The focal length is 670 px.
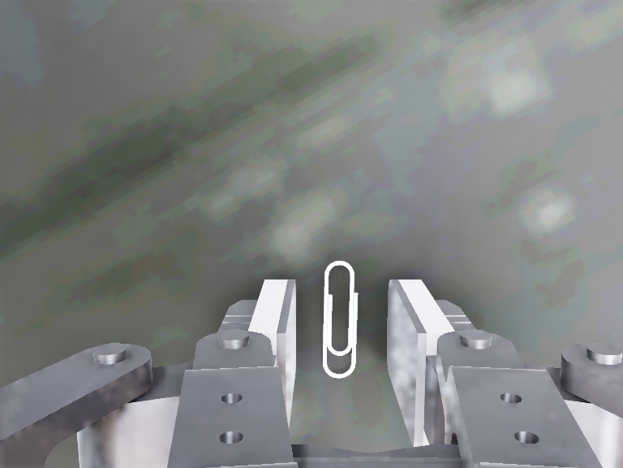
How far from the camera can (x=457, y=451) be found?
0.261 feet

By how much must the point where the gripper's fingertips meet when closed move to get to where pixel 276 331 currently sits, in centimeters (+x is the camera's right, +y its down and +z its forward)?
(-1.3, -0.5, -3.1)

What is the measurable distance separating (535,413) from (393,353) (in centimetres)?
7.0

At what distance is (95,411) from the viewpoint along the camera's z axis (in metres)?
0.09

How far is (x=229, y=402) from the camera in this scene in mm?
79

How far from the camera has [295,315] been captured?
5.99 inches

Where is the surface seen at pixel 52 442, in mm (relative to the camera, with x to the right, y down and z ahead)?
(-33, 26, 85)

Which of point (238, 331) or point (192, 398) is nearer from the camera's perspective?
point (192, 398)

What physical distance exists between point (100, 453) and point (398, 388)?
0.06 m

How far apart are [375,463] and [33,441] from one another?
1.65 inches

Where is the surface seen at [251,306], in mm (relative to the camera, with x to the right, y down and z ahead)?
(-13, 15, 142)

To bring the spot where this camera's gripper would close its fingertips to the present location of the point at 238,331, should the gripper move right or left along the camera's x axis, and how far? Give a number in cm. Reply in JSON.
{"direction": "left", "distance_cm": 1.9}

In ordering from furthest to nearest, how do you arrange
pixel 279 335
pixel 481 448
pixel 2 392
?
pixel 279 335 > pixel 2 392 > pixel 481 448

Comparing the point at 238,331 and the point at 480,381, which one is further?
the point at 238,331

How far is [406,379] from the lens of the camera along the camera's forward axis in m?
0.13

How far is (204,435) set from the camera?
6.9cm

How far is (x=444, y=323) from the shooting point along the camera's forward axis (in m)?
0.12

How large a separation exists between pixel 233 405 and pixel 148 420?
0.097 feet

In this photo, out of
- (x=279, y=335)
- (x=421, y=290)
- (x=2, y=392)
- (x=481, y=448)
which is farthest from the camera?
(x=421, y=290)

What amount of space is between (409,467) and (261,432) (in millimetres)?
17

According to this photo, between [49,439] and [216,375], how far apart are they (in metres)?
0.02

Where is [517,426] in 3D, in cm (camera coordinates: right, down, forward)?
(2.2, 2.0, 7.1)

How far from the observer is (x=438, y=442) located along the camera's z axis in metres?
0.11

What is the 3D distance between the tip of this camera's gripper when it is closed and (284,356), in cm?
3.3

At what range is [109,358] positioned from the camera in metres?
0.10

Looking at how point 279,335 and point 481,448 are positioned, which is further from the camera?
point 279,335
